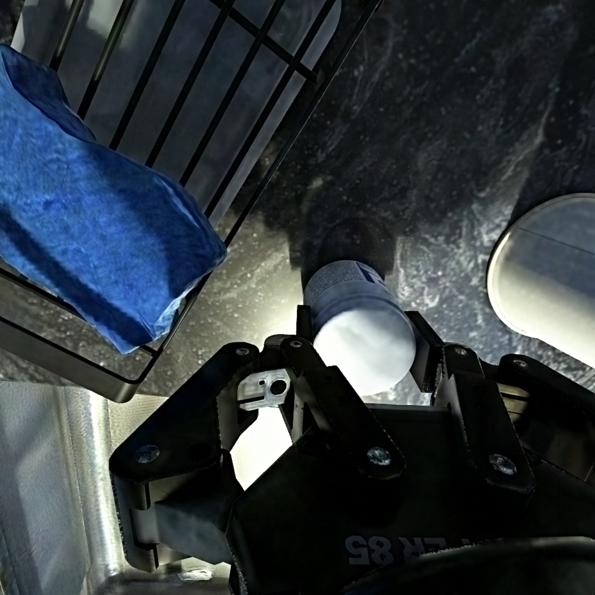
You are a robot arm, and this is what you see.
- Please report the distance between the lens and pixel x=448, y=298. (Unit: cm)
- 20.5 centimeters
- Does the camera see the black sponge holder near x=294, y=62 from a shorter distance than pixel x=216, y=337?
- yes
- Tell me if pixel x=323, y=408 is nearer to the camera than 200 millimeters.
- yes
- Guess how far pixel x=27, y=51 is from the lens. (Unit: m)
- 0.143 meters
